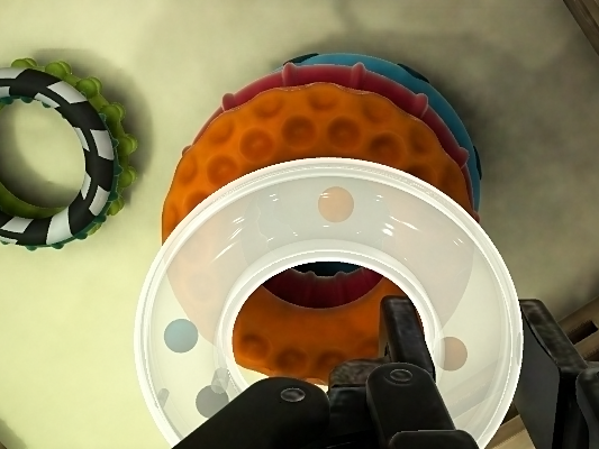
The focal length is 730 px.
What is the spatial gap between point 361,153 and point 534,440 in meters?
0.08

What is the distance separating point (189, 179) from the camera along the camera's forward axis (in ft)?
0.65

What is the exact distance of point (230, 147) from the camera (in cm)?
19.0

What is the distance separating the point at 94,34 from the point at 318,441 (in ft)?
0.64

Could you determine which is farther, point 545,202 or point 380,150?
point 545,202

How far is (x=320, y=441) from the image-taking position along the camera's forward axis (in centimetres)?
11.6

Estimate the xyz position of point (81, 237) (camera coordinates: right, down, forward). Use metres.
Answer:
(-0.077, 0.005, 0.262)

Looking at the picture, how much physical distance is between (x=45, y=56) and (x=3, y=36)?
0.052 feet

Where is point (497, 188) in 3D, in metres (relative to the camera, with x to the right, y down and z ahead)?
(0.073, -0.014, 0.269)

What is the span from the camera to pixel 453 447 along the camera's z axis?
96 millimetres

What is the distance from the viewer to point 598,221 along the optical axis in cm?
27.0

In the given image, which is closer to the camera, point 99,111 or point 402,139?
point 402,139

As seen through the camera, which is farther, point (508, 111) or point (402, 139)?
point (508, 111)

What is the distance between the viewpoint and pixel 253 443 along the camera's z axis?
106 mm

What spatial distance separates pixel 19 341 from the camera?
30.0 centimetres

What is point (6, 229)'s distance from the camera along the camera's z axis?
0.25 metres

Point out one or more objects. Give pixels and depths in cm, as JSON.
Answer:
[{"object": "clear ring", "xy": [480, 376], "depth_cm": 14.9}]

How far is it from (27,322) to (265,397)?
20.8 cm
